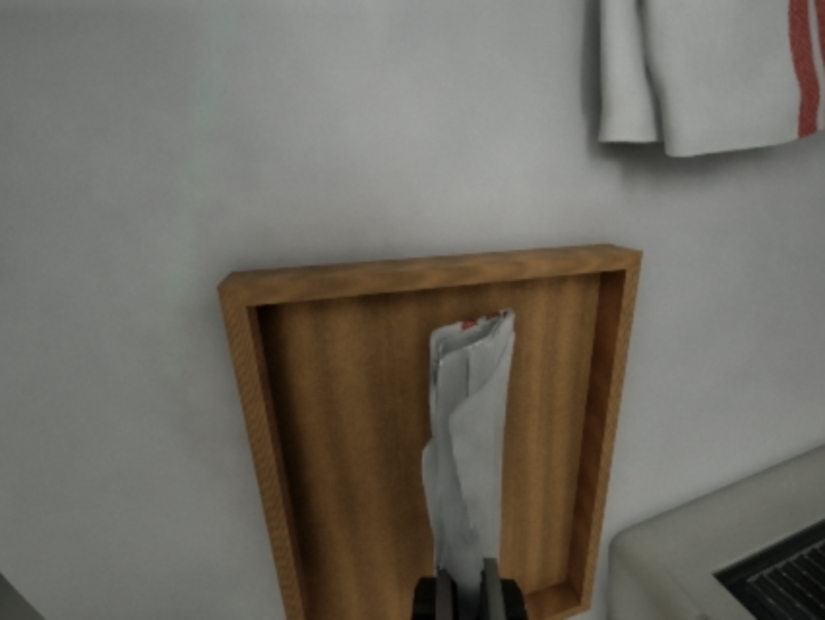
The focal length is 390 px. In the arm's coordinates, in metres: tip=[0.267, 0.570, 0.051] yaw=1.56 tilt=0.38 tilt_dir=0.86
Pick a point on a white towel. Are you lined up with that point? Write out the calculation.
White towel: at (622, 24)
Going straight down, the gripper lands at: (415, 451)
Gap right in the image: about 0.084 m
Gap up in the image: about 0.190 m
Image right, in the arm's axes = (cos(yaw), sin(yaw)) = (cos(1.56), sin(1.56)) = (0.011, 1.000)
Image up, in the arm's axes = (-sin(yaw), cos(yaw)) = (-1.000, 0.011)
Move = gap right * image right + gap up * image up = 0.084 * (0.011, 1.000) + 0.190 * (-1.000, 0.011) = (-0.189, 0.086) m
Goal = tip + move = (0.267, 0.570) + (-0.189, 0.086) = (0.078, 0.656) m
Distance to move = sqrt((-0.189)^2 + 0.086^2) = 0.208 m
Lined up (within 0.02 m)? 0.208 >= 0.02, so no
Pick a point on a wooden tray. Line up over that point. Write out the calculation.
Wooden tray: at (260, 440)
Going straight down, the gripper lands at: (415, 451)
Gap right in the image: about -0.066 m
Gap up in the image: about 0.032 m
Image right, in the arm's axes = (cos(yaw), sin(yaw)) = (cos(1.56), sin(1.56)) = (0.011, 1.000)
Image up, in the arm's axes = (-sin(yaw), cos(yaw)) = (-1.000, 0.011)
Move = gap right * image right + gap up * image up = -0.066 * (0.011, 1.000) + 0.032 * (-1.000, 0.011) = (-0.033, -0.066) m
Goal = tip + move = (0.267, 0.570) + (-0.033, -0.066) = (0.234, 0.504) m
Distance to move = sqrt((-0.033)^2 + (-0.066)^2) = 0.074 m
Lined up already (within 0.02 m)? 0.074 >= 0.02, so no
